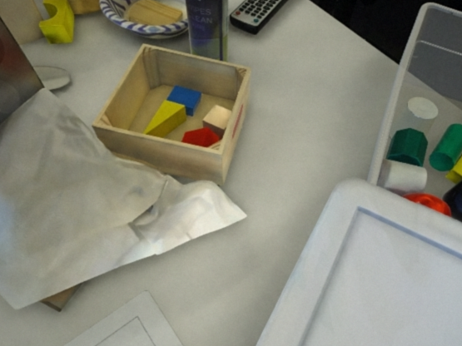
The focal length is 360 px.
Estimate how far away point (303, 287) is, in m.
0.24
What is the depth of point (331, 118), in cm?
47.6
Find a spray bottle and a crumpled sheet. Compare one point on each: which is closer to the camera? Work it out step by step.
Spray bottle: at (210, 24), depth ≈ 43.1 cm
Crumpled sheet: at (83, 217), depth ≈ 30.3 cm
Depths: 30.3 < 43.1
Closer to the camera: crumpled sheet
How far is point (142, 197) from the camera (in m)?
0.33
